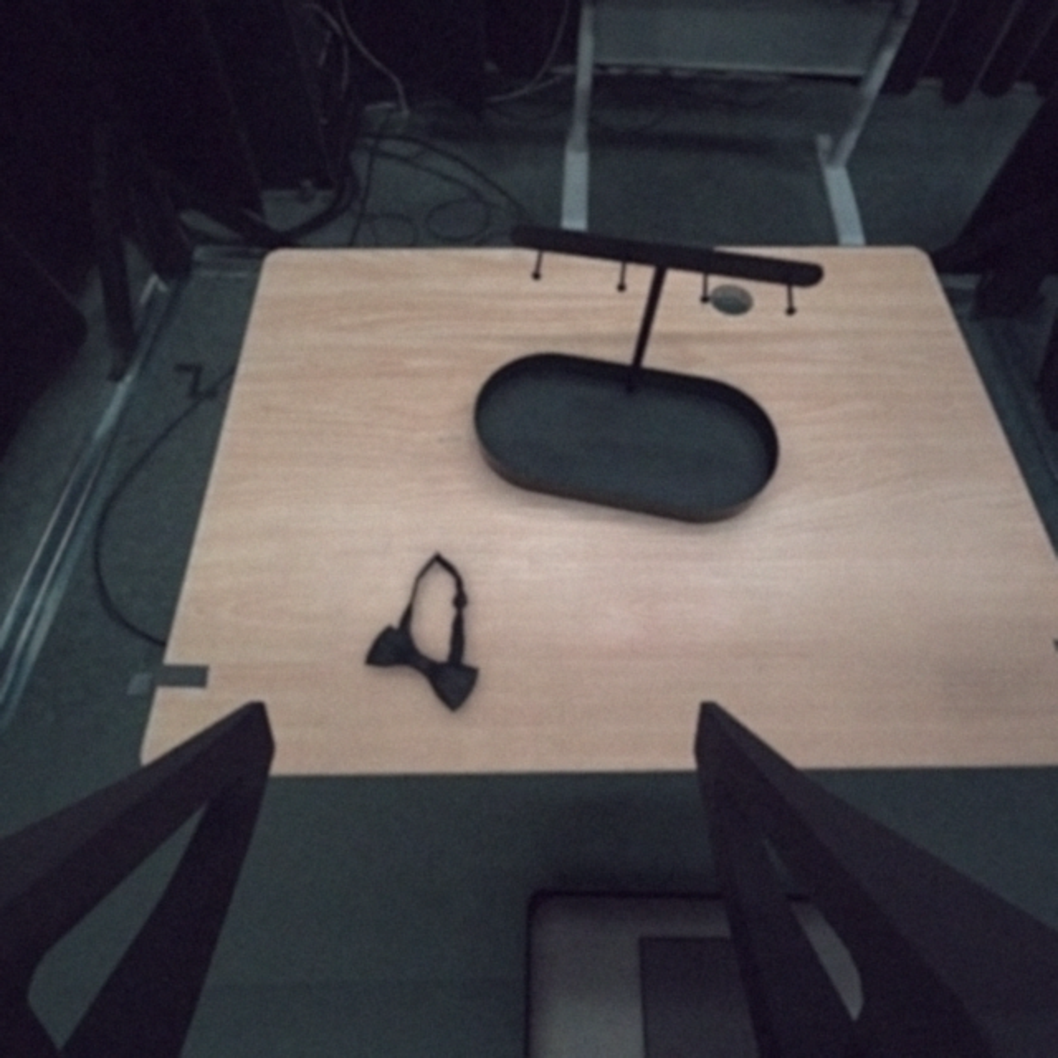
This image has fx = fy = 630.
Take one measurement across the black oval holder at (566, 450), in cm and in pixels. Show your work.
True size: about 22.9 cm
Edge pixels: (615, 508), (668, 243)
Size in pixels = sqrt((668 - 615)^2 + (508 - 243)^2) = 270 px
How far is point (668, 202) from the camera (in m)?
1.754
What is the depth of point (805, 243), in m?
1.684
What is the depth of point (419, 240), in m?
1.679
